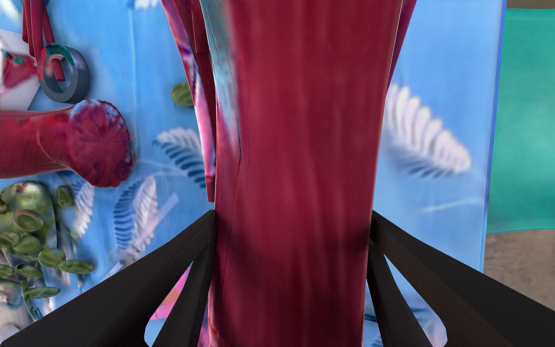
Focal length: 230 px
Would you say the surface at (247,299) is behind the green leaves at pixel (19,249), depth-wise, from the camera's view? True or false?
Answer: False.
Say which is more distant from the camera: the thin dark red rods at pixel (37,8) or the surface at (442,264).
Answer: The thin dark red rods at pixel (37,8).
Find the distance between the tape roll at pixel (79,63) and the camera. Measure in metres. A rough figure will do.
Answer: 0.24 m.
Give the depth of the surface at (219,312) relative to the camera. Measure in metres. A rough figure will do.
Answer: 0.10 m.
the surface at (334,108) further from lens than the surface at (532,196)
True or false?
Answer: False.
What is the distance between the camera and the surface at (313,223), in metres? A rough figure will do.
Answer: 0.08 m.
